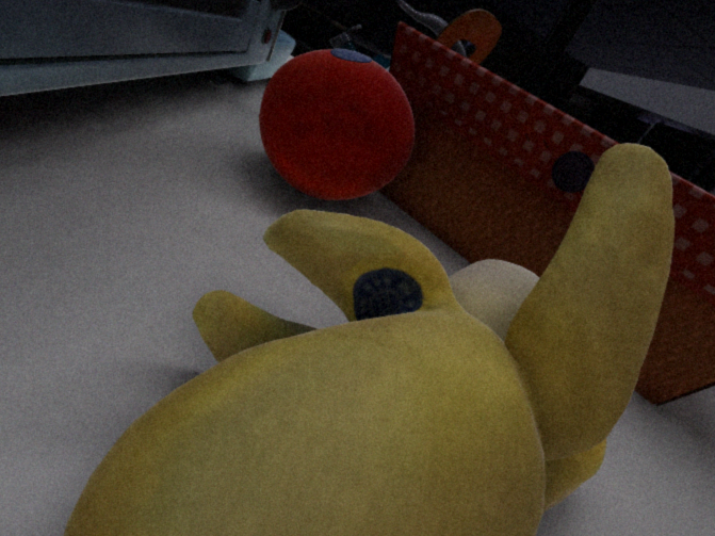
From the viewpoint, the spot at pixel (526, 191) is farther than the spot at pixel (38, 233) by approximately eight centimetres.
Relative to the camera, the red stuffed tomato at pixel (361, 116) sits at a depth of seventeen centimetres.
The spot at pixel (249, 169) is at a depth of twenty-one centimetres.
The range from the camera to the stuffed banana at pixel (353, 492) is four centimetres.
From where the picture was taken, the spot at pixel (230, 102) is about twenty-nine centimetres away.
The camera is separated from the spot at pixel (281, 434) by five centimetres.
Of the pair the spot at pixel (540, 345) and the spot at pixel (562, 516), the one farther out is the spot at pixel (562, 516).
